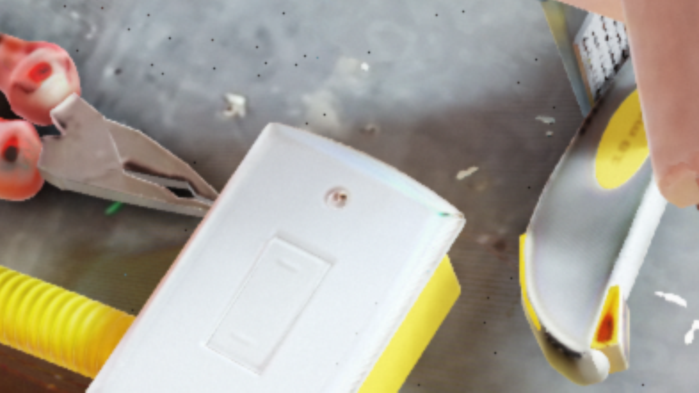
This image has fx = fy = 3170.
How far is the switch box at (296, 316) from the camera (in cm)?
102.8
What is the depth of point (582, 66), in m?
1.008
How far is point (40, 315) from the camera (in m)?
1.043
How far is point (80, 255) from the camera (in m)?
1.085
